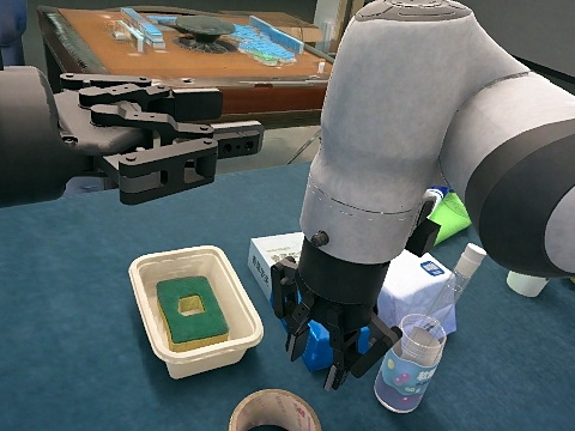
How far back is the beige plastic box at (x=149, y=274) relative to the yellow tape roll at (x=290, y=405), as seen by the camera, in centimetres? 14.0 cm more distance.
the point at (x=574, y=196) vs the clear tube at (x=443, y=299), which is further away The more distant is the clear tube at (x=443, y=299).
Tell me how far into the scene the point at (x=113, y=259) sits, measured from the camera. Answer in centimetres. The point at (x=113, y=259) sits about 71.0 cm away.
What's the camera's distance to the point at (x=77, y=226), in centimetres? Roughly 76.1 cm.
